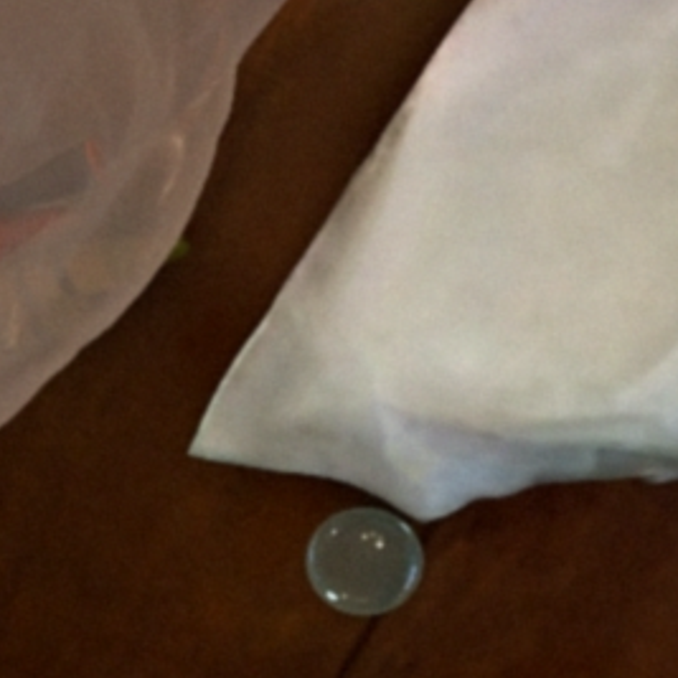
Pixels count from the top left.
real distance the glass bead @ <392, 559> to the spot at <605, 674> ... 49 millimeters.
real distance the spot at <646, 168> to the spot at <676, 448> ... 43 millimeters.
real distance the spot at <364, 46> to the spot at <537, 128> ... 36 millimeters.
real distance the spot at <26, 674> to the spot at <450, 323> ... 110 millimeters.
the glass bead @ <392, 559> distance from lens ... 175 millimeters.
the spot at <26, 674> vs the spot at <537, 128> nearer ... The spot at <537, 128>.
